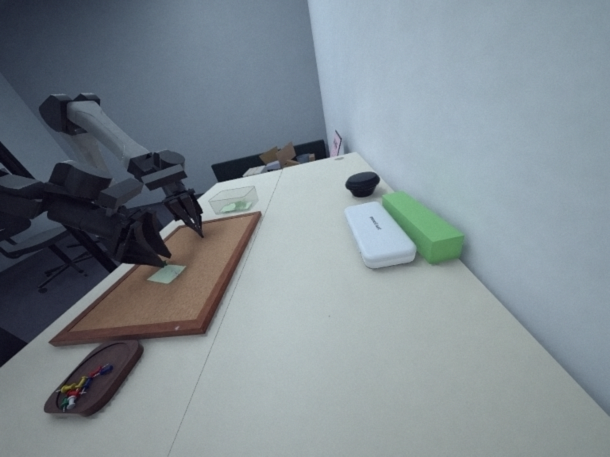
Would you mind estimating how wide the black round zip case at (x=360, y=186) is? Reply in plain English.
It's about 0.089 metres across.

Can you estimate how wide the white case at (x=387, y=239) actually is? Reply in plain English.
I'd say 0.091 metres.

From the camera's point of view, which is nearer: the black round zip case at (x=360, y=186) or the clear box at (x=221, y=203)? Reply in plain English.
Going with the black round zip case.

